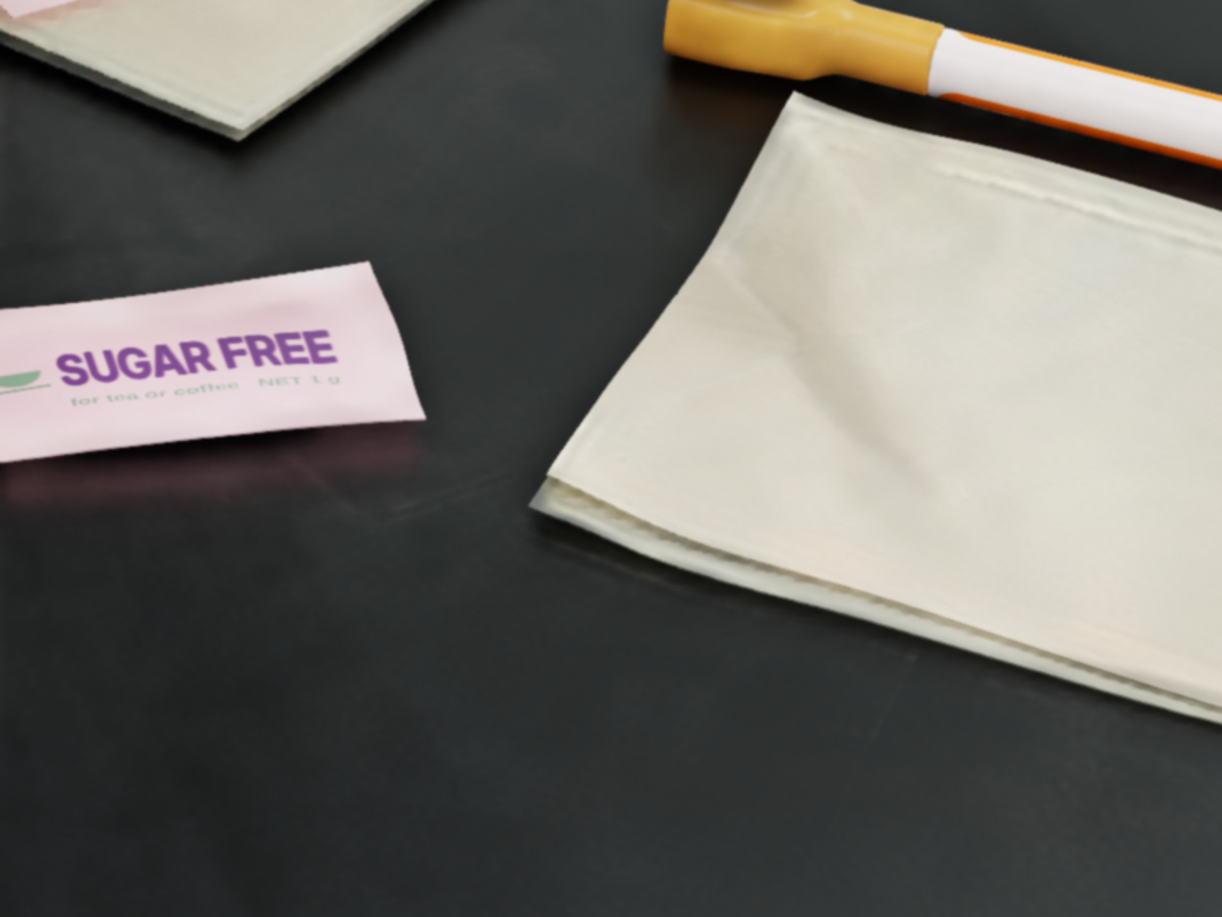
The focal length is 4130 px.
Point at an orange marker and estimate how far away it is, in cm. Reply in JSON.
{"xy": [1063, 96], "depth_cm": 59.4}
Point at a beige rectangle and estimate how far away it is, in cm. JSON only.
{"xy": [1125, 402], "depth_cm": 54.4}
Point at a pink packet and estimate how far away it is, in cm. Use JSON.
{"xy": [233, 350], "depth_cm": 53.4}
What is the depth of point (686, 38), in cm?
60.3
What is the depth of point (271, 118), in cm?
58.4
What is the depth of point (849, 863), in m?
0.471
